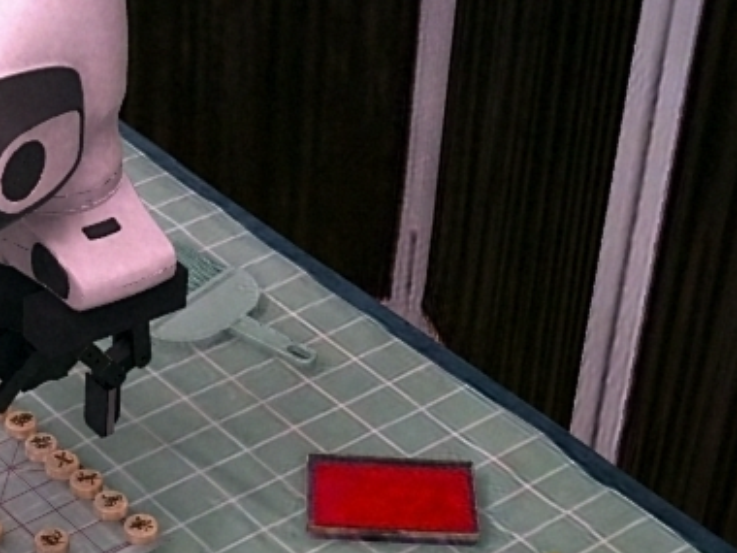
Question: What's the depth to pixel <225, 524> (feet)?
Answer: 5.2

Question: depth of the red box near <416, 517>
Report lengths in feet.
Answer: 5.2

Question: If you measured straight from the red box near <416, 517> to pixel <363, 260> with a ruler, what would you get (feet)?
Answer: 3.5

Question: In this photo, does pixel <177, 10> lie less than 5 feet from the point the shot was taken from? Return a boolean.
Answer: False

Question: For this image, determine the depth of pixel <322, 175>. Report lengths in feet.
Answer: 8.4

Question: I want to know how far pixel <421, 53> is from pixel <334, 169>. Report lengths in feet.
Answer: 0.6

